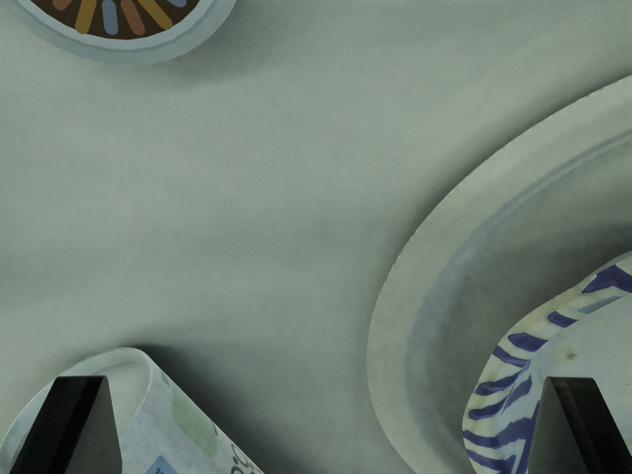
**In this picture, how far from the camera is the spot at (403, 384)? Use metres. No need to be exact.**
0.24

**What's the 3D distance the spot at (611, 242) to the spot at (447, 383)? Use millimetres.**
75

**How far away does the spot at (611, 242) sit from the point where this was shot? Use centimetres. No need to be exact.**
22

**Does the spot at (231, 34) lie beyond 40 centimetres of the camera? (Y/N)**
N.

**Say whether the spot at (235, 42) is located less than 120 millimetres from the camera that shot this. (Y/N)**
N.

